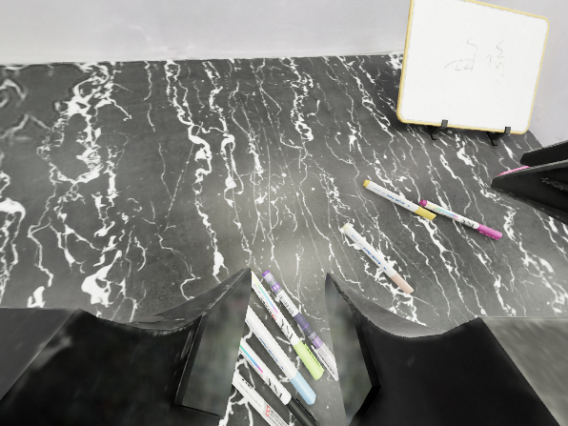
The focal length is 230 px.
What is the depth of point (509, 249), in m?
0.38
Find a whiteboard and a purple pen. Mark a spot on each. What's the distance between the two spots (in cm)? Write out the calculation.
Whiteboard: pixel (456, 56), depth ~ 41.8 cm
Purple pen: pixel (293, 308), depth ~ 27.3 cm
Difference across the image ~ 48.6 cm
Depth difference = 41.8 - 27.3 = 14.5 cm
Distance = sqrt(difference across the image**2 + depth difference**2) = sqrt(48.6**2 + 14.5**2) = 50.7 cm
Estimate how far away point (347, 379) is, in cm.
9.4
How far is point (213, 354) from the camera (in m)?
0.08
